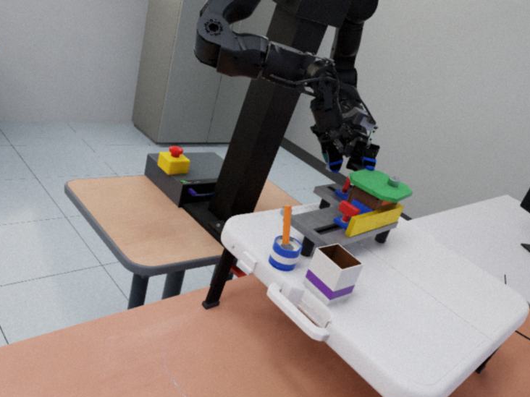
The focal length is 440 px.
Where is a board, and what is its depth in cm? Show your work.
Position in the image: (376, 180)
Edge pixels: (354, 171), (405, 198)
Apparent size = √((405 − 354)² + (198 − 171)²) = 58 px
Actual size ≈ 12.5 cm
Distance = focal length × actual size / apparent size = 440 × 12.5 / 58 = 94.8 cm
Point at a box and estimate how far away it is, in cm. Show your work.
Position in the image: (329, 261)
Edge pixels: (320, 300), (343, 248)
Apparent size = √((343 − 320)² + (300 − 248)²) = 57 px
Actual size ≈ 9.9 cm
Distance = focal length × actual size / apparent size = 440 × 9.9 / 57 = 76.4 cm
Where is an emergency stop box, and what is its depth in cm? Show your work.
Position in the image: (177, 163)
Edge pixels: (158, 160), (189, 160)
Apparent size = 189 − 158 = 31 px
Actual size ≈ 9.1 cm
Distance = focal length × actual size / apparent size = 440 × 9.1 / 31 = 129.2 cm
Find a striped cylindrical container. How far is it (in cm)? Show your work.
Position in the image: (279, 262)
Edge pixels: (271, 248), (299, 258)
Apparent size = √((299 − 271)² + (258 − 248)²) = 30 px
Actual size ≈ 5.2 cm
Distance = focal length × actual size / apparent size = 440 × 5.2 / 30 = 76.3 cm
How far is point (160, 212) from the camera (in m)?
1.217
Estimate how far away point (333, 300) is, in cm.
74.4
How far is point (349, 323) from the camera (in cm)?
72.1
